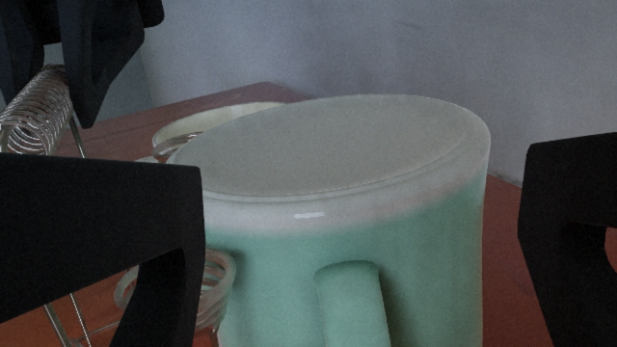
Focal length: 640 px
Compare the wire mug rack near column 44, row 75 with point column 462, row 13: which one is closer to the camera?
the wire mug rack near column 44, row 75
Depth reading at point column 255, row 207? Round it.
around 0.15 metres
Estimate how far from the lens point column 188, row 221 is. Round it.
around 0.08 metres
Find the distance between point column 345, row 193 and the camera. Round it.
around 0.15 metres
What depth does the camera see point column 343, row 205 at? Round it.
around 0.15 metres
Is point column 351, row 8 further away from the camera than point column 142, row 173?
yes
